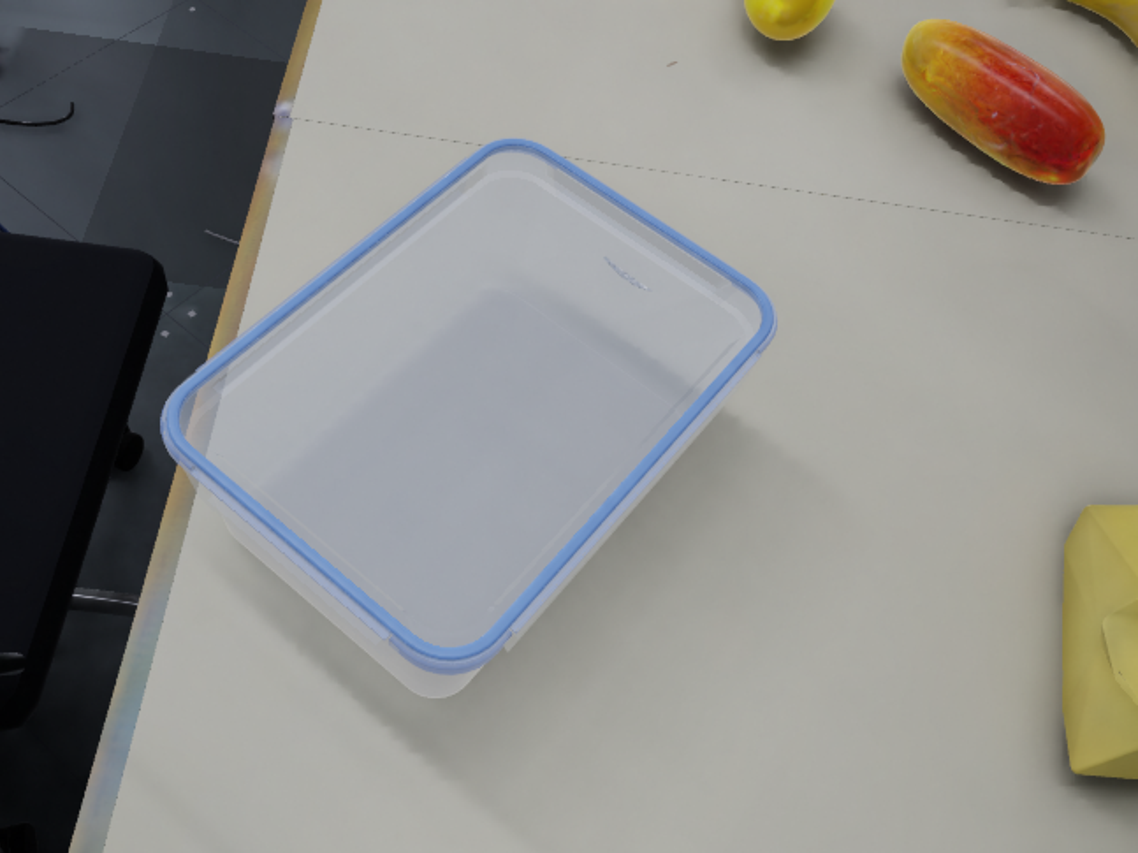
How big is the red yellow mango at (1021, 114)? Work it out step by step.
Actual size ≈ 11.5 cm
Edge pixels: (905, 37), (1093, 162)
Size in the image = √((1093 − 905)² + (162 − 37)²) = 226 px
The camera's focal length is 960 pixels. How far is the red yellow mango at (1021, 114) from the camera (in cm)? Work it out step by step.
Depth = focal length × actual size / size in the image = 960 × 11.5 / 226 = 48.8 cm
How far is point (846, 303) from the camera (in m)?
0.459
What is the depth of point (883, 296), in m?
0.462
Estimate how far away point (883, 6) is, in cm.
56.9
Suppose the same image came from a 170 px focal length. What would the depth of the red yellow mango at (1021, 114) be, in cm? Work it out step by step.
Depth = focal length × actual size / size in the image = 170 × 11.5 / 226 = 8.7 cm
